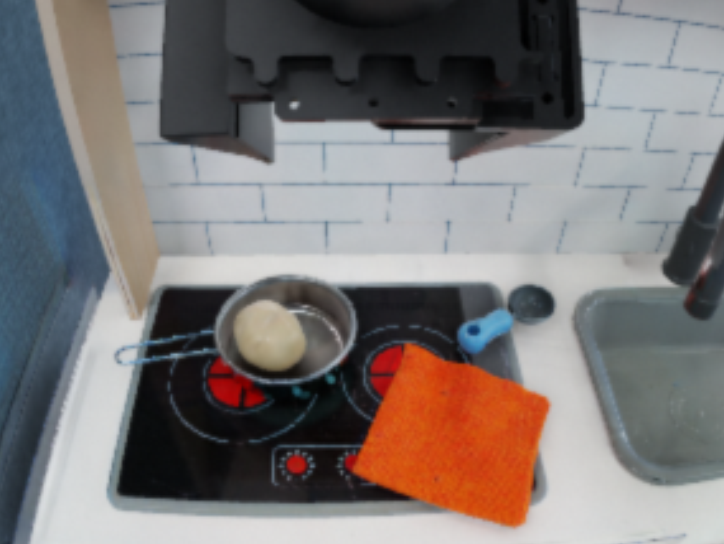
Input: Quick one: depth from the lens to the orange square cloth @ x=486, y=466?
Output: The depth is 384 mm.
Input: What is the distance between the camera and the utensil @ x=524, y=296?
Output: That's 492 mm.
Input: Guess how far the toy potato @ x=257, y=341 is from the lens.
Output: 418 mm.
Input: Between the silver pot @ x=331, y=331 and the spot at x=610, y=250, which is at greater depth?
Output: The spot at x=610, y=250 is farther.
